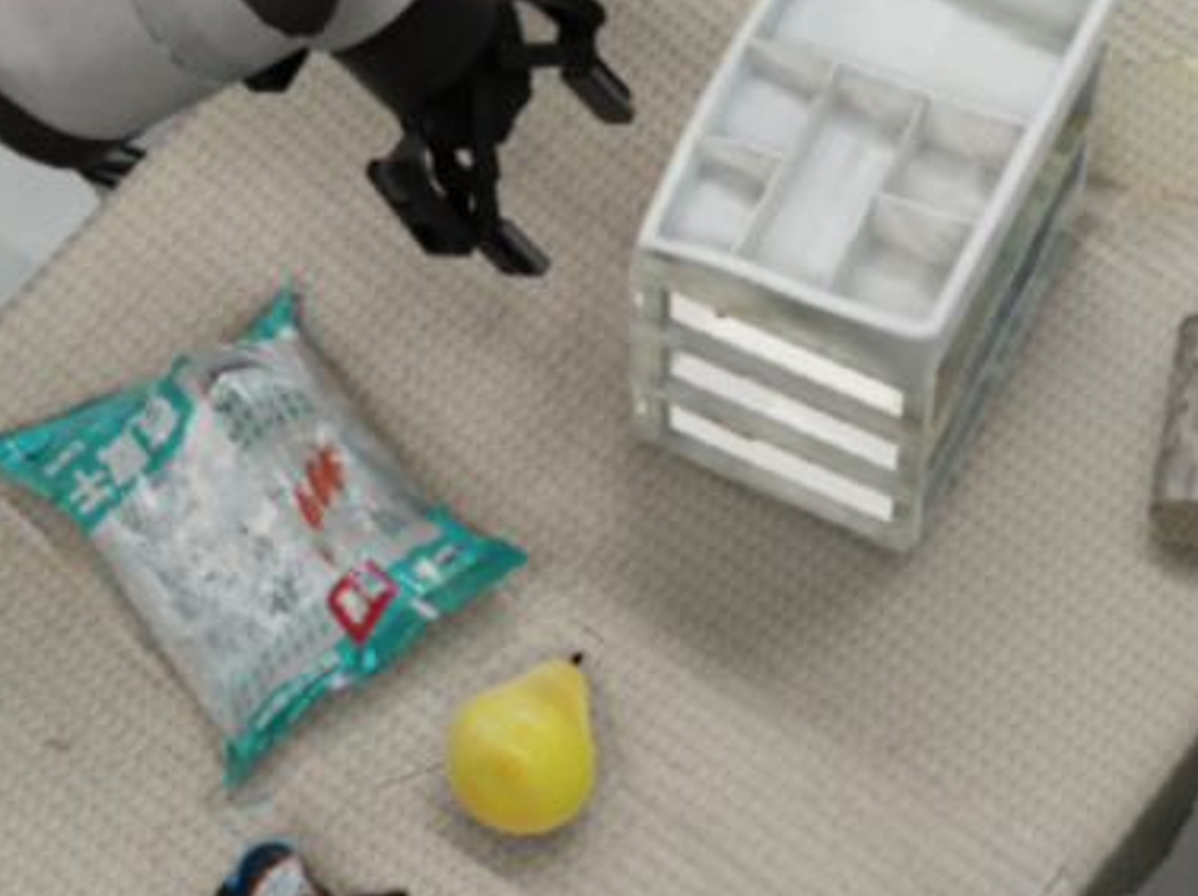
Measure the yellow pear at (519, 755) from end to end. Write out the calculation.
Physical span: about 7.3 cm
Edges: (510, 680), (529, 831)
Span in pixels = sqrt((529 - 510)^2 + (831 - 680)^2) = 152 px
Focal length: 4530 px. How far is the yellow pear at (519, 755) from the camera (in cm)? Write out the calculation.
Distance from the camera = focal length * physical span / span in pixels = 4530 * 7.3 / 152 = 217.6 cm
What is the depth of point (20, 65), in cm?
193.7
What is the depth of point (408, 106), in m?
2.084
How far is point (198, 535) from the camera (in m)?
2.226
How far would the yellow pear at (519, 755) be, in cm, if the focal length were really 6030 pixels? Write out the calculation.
Distance from the camera = focal length * physical span / span in pixels = 6030 * 7.3 / 152 = 289.6 cm
